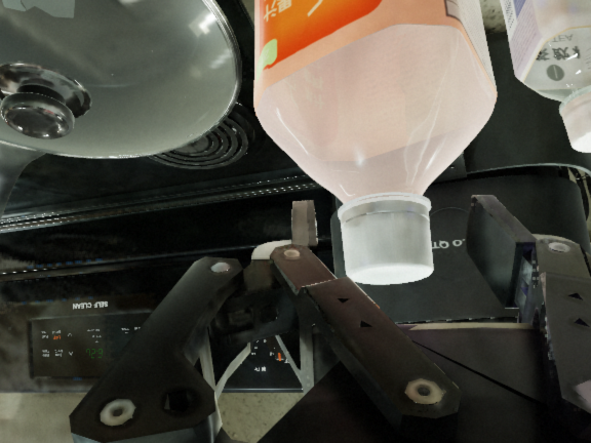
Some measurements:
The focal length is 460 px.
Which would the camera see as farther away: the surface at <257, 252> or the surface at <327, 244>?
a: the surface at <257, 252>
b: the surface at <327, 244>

b

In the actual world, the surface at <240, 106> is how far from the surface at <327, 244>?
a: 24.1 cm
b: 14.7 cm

a

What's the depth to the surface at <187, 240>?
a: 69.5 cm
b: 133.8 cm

a

